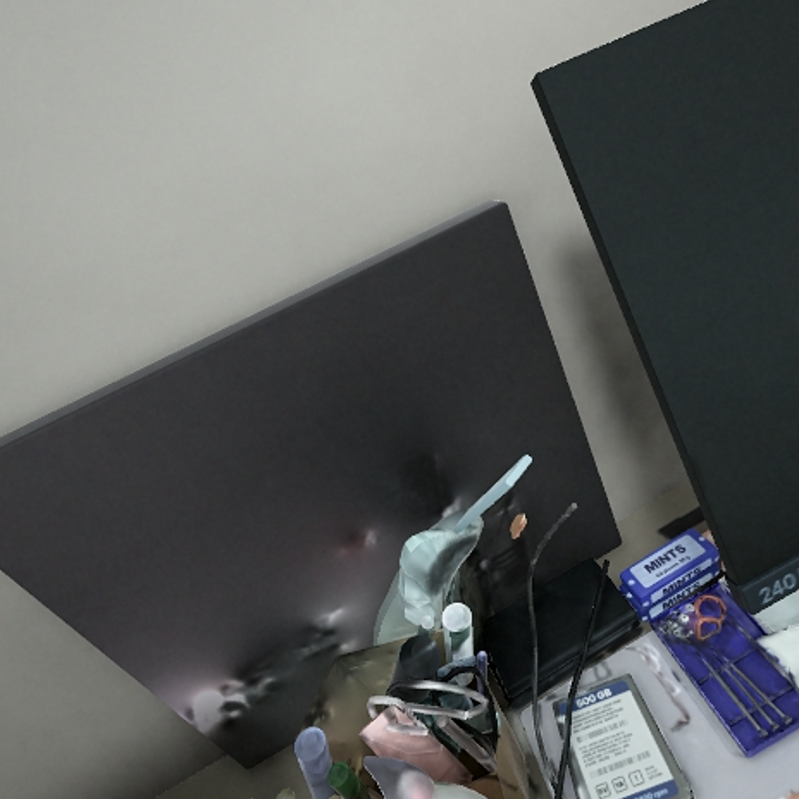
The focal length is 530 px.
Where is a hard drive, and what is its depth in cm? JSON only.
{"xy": [603, 732], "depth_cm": 41.9}
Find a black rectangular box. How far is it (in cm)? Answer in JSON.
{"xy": [569, 589], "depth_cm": 51.8}
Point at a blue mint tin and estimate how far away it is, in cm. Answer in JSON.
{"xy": [674, 560], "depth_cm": 49.2}
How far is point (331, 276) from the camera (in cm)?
40.3
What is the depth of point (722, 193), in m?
0.292
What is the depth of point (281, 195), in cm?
37.1
